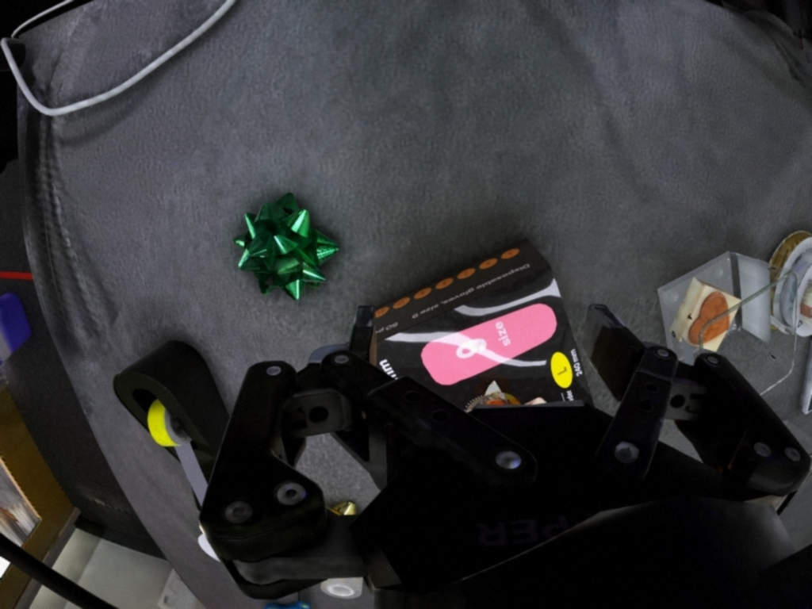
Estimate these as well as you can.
Before grasping the tape roll at 174,437, what lateral and vertical alignment move is needed? Give it in meters. Just the number. Use signs: + is right and up. -0.214, -0.136
I need the approach-axis distance from the fingertips to the surface at 449,210. Give it in meters. Just the number. 0.116
Are the gripper and the surface at 351,105 aligned to within 0.05 m? no
What left-right shift would put the TCP in line with the green bow at 280,253? Give it in meters. Just the number. Positive means right. -0.110
The surface at 449,210: lateral and vertical shift needed to align the TCP? Give it in meters. Just the number. Positive means right and up. -0.002, +0.020
